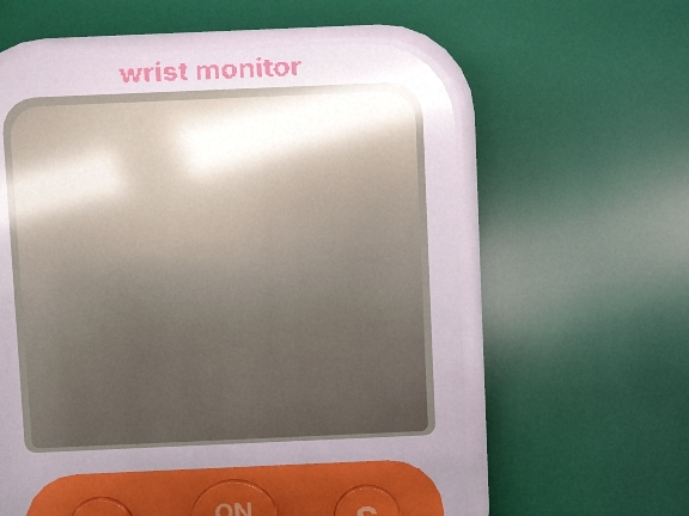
Q: Distance of pixel (73, 99) from the lens, in m? Digits only.
A: 0.11
Q: Pixel (244, 284) vs pixel (636, 434): is the first one farther from the camera?
A: no
Q: Distance of pixel (194, 270) from the lens, in m? Digits only.
A: 0.11
Q: Give me the range from the camera to pixel (49, 85). In m, please. Digits only.
A: 0.11
Q: How far off is pixel (416, 201) from pixel (636, 434), in m? Digits only.
A: 0.06
